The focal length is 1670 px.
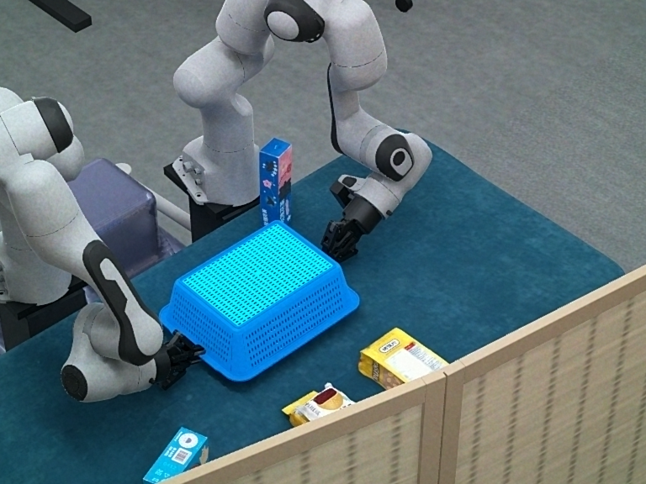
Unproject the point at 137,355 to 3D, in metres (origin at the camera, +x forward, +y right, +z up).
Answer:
(3.007, -0.333, -0.205)

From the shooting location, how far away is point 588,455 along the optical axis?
95.25 inches

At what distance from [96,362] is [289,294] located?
17.29 inches

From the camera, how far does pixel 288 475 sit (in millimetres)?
2049

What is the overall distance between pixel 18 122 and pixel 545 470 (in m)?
1.135

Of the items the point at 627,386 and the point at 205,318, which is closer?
the point at 627,386

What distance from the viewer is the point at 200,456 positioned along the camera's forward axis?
2.985 metres

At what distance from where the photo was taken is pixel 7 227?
10.953 ft

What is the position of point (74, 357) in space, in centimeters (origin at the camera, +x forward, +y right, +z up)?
(304.9, -45.3, -21.1)

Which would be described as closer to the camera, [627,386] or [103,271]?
[627,386]

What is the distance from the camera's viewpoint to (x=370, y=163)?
3443 millimetres

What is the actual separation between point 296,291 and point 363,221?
0.882 ft

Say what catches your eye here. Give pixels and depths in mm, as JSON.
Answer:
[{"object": "blue basket", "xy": [272, 238], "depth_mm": 3419}]

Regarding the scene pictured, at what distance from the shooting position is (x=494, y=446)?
2.250 m

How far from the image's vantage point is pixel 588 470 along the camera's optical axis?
2.445m

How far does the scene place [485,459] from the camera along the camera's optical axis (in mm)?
2257

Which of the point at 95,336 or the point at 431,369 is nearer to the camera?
the point at 95,336

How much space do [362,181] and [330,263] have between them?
9.33 inches
